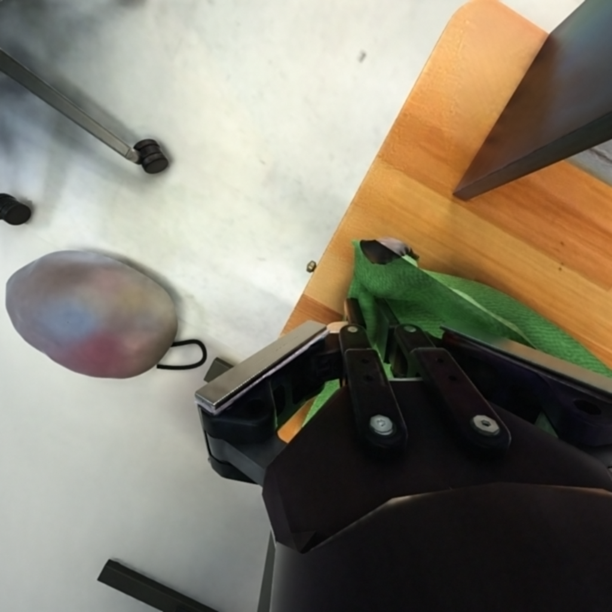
For this image, determine the depth of the surface at (56, 303). Use cm. -> 62.6 centimeters
Of the surface at (39, 128) and the surface at (488, 168), which is a longer way from the camera? -> the surface at (39, 128)
Okay, how far behind the bag seen at (115, 341) does the surface at (12, 403) sit in cm? -> 20.2 centimeters
Say whether the office chair seen at (151, 159) is located less than 200 centimeters from the camera that shot this. -> yes
